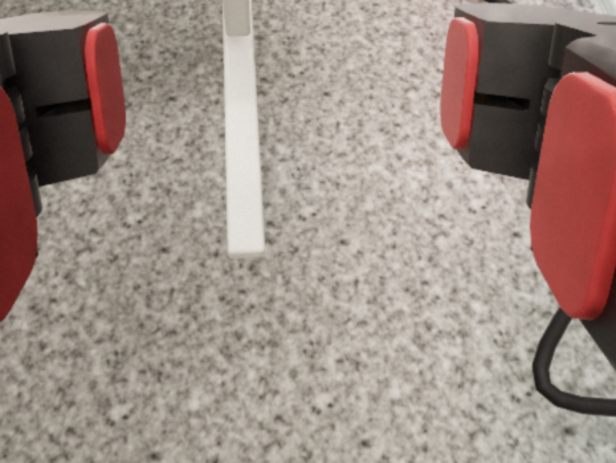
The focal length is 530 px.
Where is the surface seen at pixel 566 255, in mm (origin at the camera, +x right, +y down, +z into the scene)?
(39, 3, 83)

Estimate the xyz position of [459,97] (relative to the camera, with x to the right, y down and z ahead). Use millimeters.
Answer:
(40, -37, 138)

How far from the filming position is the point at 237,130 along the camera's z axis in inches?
29.96

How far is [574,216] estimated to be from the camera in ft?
0.26

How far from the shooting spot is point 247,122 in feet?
2.52

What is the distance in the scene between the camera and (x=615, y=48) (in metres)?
0.08

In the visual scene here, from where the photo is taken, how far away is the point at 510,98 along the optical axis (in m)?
0.14

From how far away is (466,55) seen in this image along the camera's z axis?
0.423 ft

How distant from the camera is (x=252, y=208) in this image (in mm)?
725

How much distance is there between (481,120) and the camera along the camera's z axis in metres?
0.13

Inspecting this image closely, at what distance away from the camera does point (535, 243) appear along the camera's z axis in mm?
96
